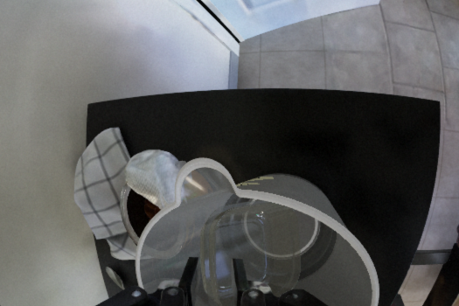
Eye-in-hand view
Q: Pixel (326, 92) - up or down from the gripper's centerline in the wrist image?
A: up
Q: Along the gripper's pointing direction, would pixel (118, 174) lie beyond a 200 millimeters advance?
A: no
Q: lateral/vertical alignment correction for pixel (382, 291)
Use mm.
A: 176 to the right, then 69 down
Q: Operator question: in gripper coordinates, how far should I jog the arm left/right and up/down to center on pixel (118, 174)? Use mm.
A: 133 to the left, then 48 up
